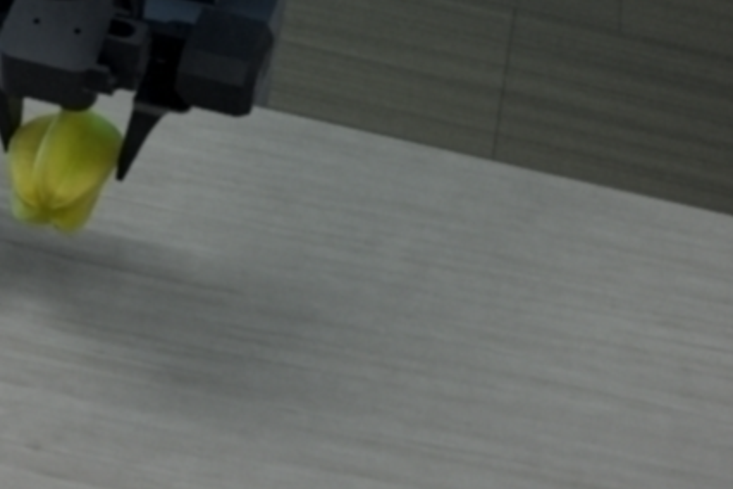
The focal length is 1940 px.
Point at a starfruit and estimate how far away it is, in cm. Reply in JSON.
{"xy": [49, 191], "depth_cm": 98.4}
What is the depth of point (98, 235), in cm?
110.8
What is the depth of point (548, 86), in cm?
275.3
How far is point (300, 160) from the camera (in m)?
1.213
